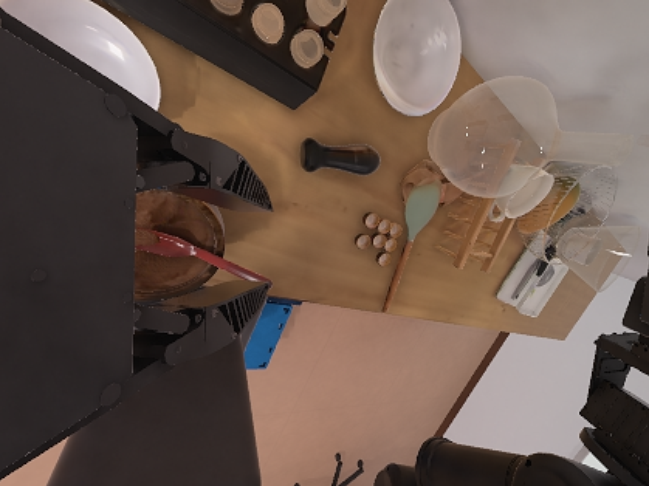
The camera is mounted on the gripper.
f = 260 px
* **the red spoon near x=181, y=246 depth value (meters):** 0.298
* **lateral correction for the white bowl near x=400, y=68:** right
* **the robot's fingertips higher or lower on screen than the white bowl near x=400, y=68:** lower
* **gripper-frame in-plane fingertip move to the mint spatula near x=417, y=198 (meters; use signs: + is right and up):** 0.140, 0.094
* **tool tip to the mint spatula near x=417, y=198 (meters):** 0.399
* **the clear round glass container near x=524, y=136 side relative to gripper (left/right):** right
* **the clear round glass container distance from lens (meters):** 0.344
